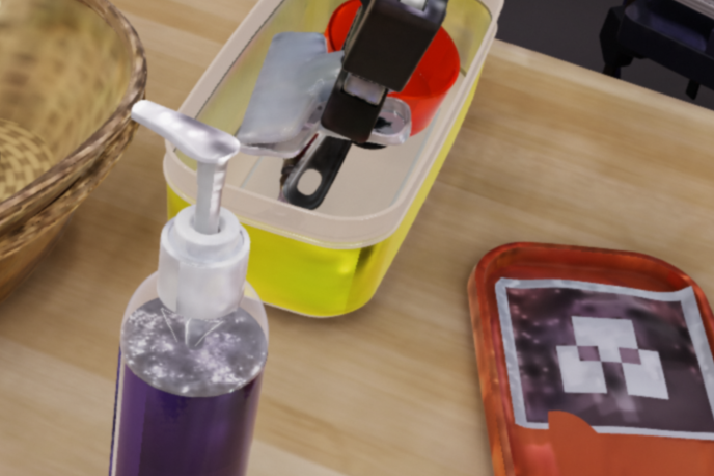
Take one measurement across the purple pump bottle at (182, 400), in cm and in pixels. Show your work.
Real size ~ 4.7 cm
Endpoints: (115, 395), (258, 407)
Size in pixels = sqrt((258 - 115)**2 + (407 - 395)**2) = 144 px
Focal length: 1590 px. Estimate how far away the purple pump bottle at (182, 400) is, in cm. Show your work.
Distance = focal length * real size / size in pixels = 1590 * 4.7 / 144 = 51.9 cm
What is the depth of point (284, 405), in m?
0.676
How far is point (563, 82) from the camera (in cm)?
90.4
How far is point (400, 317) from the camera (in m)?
0.730
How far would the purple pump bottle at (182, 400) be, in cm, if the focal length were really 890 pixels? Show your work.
Distance = focal length * real size / size in pixels = 890 * 4.7 / 144 = 29.0 cm
